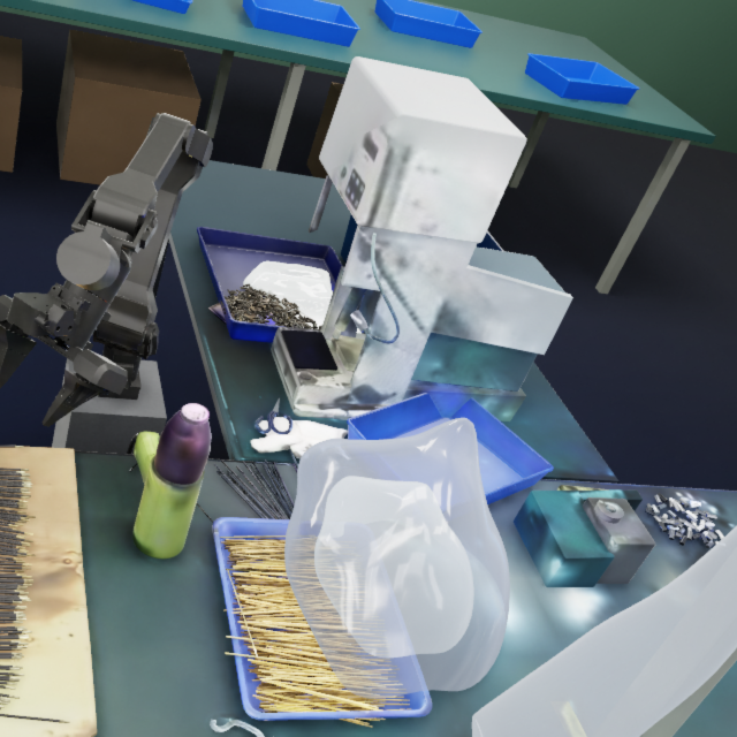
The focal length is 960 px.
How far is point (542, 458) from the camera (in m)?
1.513
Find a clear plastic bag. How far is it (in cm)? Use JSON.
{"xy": [380, 564], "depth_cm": 108.8}
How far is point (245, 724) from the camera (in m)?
1.026
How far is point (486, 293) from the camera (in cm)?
145.0
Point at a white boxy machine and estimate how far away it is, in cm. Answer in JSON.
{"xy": [457, 331], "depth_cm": 148.4}
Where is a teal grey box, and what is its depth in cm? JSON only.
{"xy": [577, 527], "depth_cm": 134.8}
